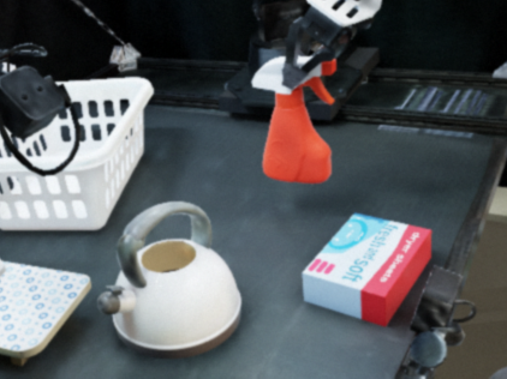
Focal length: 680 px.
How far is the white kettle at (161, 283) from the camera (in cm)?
60.7
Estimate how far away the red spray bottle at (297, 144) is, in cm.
78.9
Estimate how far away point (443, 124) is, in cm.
95.3
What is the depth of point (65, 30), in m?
1.29
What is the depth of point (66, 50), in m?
1.30
